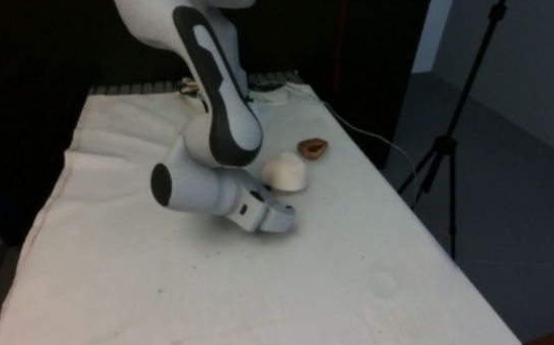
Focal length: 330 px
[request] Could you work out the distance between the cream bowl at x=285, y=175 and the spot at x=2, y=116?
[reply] around 44.4 inches
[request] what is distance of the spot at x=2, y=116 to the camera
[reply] around 48.6 inches
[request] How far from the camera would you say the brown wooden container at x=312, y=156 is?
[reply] around 34.9 inches
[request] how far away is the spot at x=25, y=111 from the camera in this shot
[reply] around 49.4 inches
